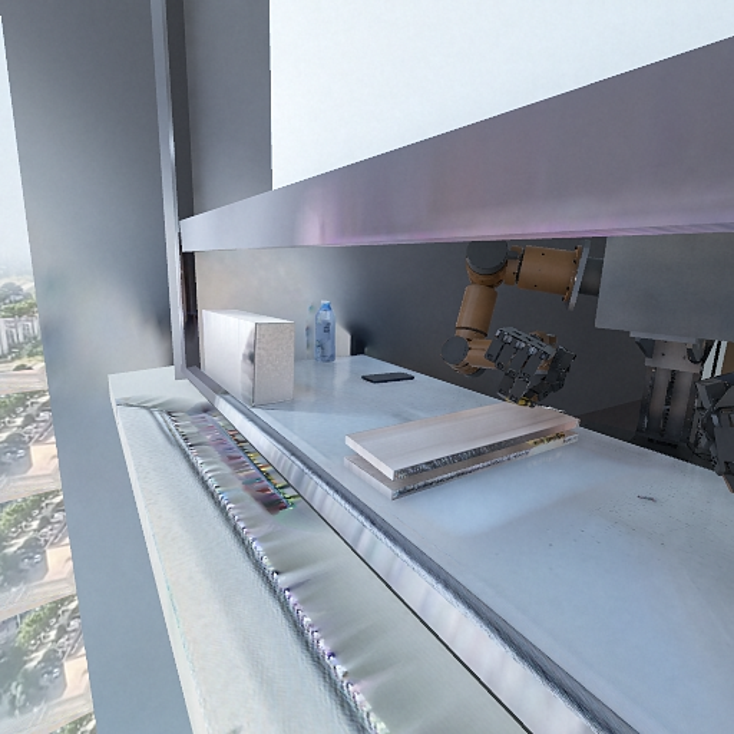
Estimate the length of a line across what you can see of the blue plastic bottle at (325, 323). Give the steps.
Physical span ≈ 24.3 cm
Endpoints: (324, 362), (326, 301)
Span in the image = √((326 - 324)² + (362 - 301)²) = 61 px
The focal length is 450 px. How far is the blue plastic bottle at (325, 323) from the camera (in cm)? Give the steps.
Distance = focal length · physical span / span in the image = 450 · 24.3 / 61 = 179.3 cm
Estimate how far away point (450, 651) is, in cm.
50.0
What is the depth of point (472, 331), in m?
1.429
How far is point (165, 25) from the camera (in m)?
1.331
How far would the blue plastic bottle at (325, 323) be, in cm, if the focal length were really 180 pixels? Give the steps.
Distance = focal length · physical span / span in the image = 180 · 24.3 / 61 = 71.7 cm
